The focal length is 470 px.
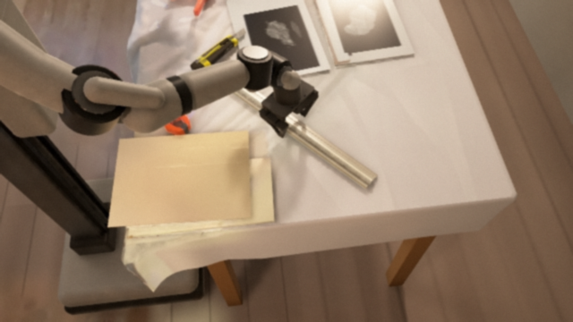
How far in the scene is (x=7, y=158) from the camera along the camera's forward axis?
1.142 m

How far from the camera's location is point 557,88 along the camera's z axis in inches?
86.23

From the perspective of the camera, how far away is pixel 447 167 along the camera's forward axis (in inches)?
39.92

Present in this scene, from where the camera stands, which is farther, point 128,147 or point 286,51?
point 286,51

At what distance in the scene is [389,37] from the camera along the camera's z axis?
120.2 cm

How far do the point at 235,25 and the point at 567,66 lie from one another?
5.354 ft

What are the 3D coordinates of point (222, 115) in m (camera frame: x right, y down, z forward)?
(-0.148, -0.104, 1.095)

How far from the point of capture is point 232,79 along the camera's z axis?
78.4 centimetres

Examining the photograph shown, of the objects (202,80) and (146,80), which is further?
(146,80)

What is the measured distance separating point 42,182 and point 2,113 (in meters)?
0.357

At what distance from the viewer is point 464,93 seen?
1113mm

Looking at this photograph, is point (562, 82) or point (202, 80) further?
point (562, 82)

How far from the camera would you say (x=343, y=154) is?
103.0 cm

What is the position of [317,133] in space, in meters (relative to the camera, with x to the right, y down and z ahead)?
(0.069, -0.061, 1.060)

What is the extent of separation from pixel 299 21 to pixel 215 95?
0.555m

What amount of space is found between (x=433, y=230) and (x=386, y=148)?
0.232 m

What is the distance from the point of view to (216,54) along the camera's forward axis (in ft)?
3.817
